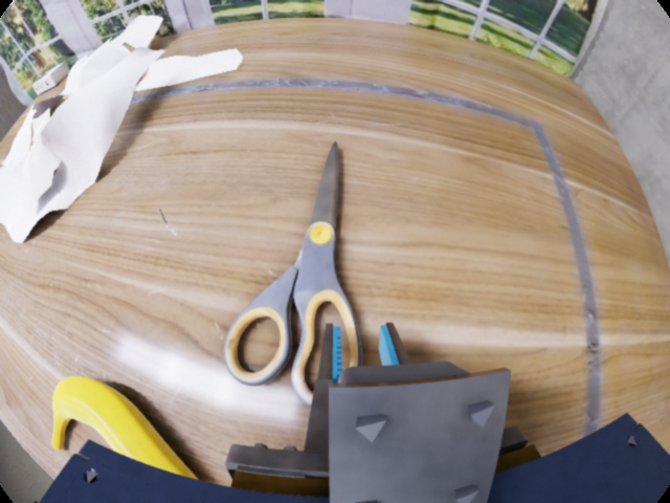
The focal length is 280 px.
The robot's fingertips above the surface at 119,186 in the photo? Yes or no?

No.

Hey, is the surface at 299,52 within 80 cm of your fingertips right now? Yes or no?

Yes.

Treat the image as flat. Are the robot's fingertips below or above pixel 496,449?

Above.

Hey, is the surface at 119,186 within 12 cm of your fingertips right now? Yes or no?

No.

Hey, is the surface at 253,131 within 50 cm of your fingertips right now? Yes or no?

Yes.

